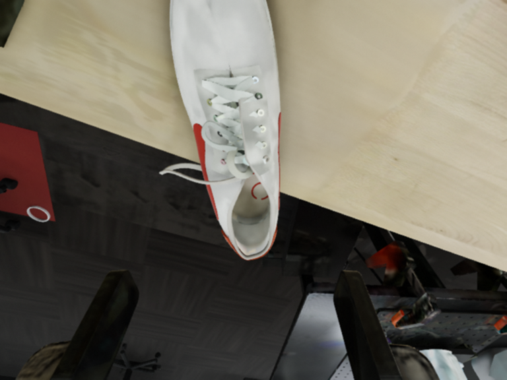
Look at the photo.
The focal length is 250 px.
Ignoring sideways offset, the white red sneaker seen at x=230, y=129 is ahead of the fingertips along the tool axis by 4.0 inches.
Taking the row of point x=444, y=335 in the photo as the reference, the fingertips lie above it.
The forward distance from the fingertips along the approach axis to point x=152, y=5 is 6.2 inches.
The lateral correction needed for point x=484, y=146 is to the right.
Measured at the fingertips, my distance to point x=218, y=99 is 4.7 inches.
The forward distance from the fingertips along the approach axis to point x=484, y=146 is 6.2 inches.
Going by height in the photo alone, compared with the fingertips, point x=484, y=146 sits higher.
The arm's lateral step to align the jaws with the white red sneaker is 0.4 inches left.
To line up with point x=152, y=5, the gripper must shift left.
